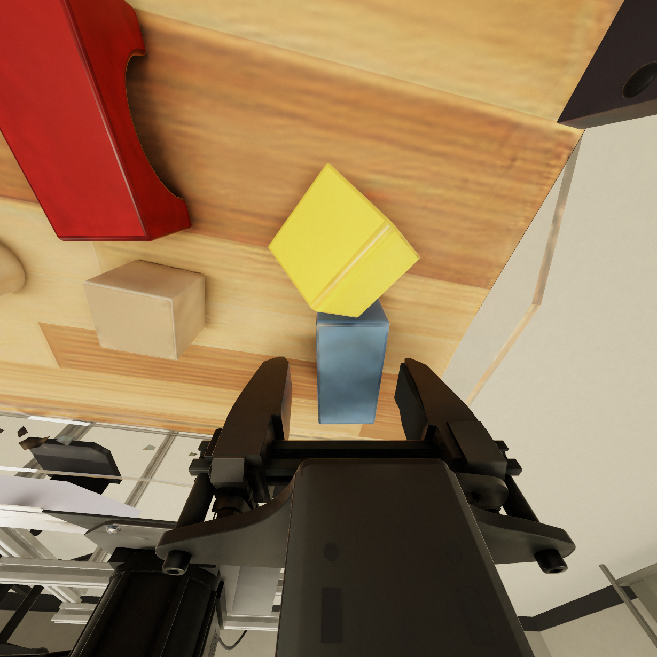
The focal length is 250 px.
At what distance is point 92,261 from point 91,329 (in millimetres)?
41

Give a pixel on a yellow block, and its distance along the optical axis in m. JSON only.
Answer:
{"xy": [361, 260], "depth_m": 0.061}

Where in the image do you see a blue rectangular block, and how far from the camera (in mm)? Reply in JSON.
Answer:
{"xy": [351, 349], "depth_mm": 100}

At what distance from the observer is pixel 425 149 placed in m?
0.09

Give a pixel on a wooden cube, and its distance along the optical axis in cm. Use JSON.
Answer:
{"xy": [138, 320], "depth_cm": 9.2}

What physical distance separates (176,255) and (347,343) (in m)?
0.09

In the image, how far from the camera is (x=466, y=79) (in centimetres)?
8.0

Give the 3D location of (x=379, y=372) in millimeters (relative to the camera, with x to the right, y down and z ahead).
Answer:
(22, 19, 106)

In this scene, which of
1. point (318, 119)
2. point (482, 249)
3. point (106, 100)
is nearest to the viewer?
point (106, 100)

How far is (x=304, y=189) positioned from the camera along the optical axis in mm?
96

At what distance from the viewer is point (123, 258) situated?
109 millimetres

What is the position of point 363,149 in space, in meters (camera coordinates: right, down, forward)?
(0.013, -0.065, 0.090)

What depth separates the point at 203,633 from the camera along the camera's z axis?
0.20 metres

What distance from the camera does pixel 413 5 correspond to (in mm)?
72

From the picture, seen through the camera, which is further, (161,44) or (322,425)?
(322,425)

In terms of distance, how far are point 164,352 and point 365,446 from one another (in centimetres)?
8.7

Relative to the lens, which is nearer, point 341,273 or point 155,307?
point 341,273

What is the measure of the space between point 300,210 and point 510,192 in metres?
0.09

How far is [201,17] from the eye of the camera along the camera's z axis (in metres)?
0.07

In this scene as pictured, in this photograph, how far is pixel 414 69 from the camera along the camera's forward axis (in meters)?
0.08
